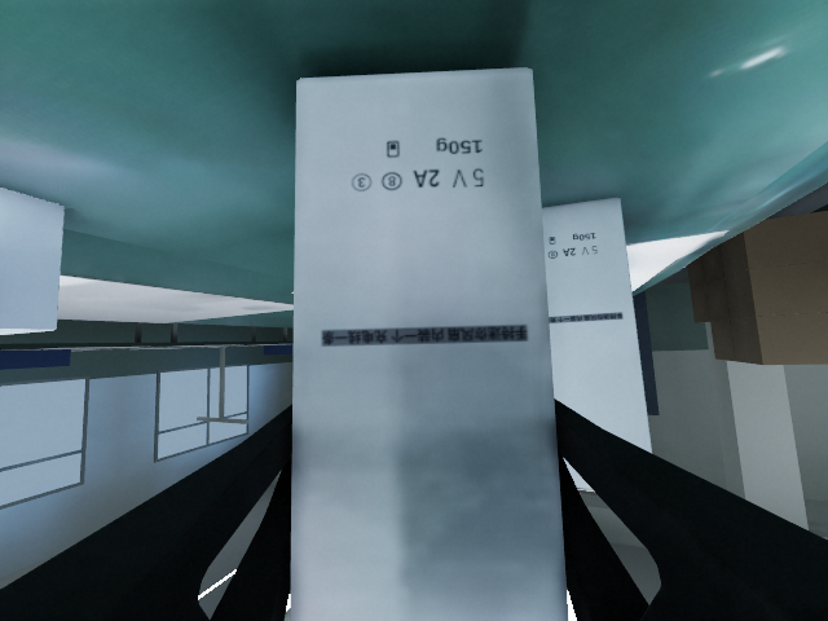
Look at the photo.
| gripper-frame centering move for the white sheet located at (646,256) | right: 26 cm, down: 4 cm |
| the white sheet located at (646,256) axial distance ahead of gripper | 27 cm |
